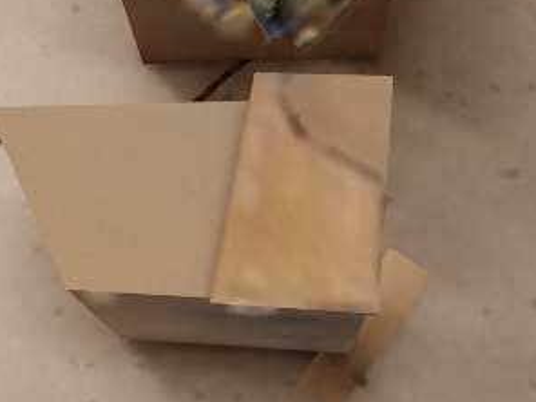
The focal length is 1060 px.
the carton at (256, 272) real width: 9.6 inches
